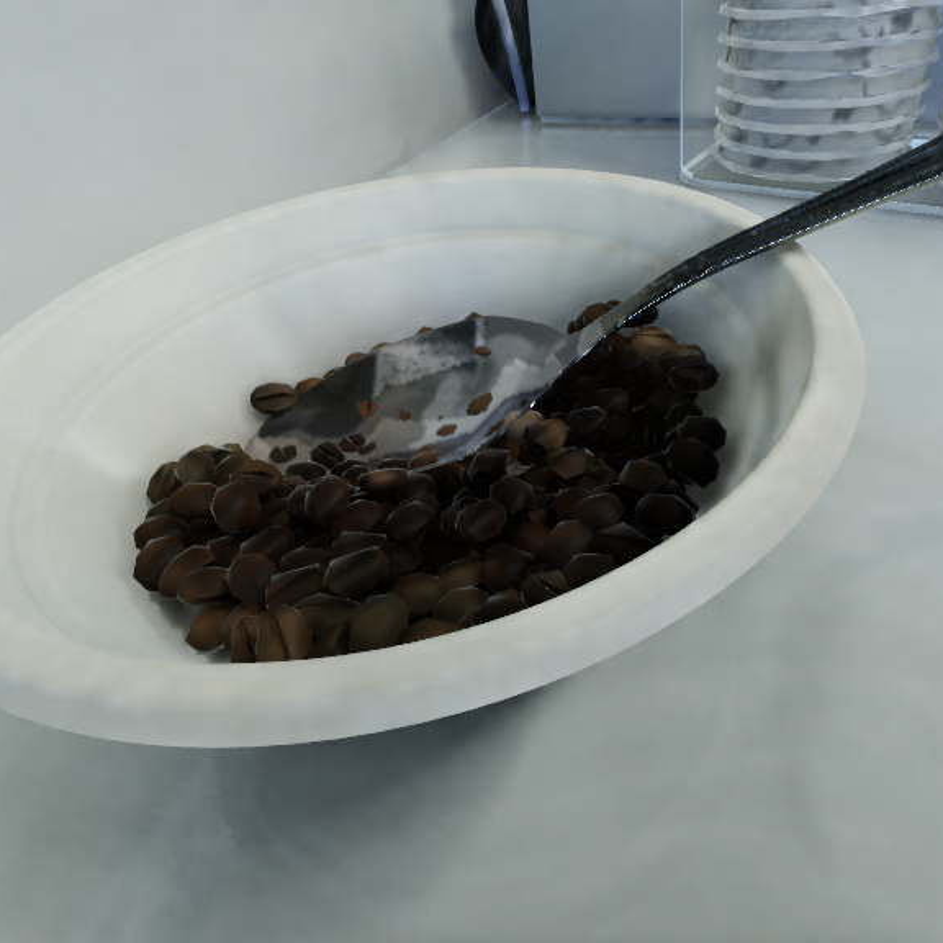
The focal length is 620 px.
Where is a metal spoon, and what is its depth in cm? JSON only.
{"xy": [426, 385], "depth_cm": 15.4}
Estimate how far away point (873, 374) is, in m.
0.175
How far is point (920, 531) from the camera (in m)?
0.133
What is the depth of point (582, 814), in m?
0.098
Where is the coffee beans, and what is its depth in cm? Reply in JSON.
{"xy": [202, 469], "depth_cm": 12.5}
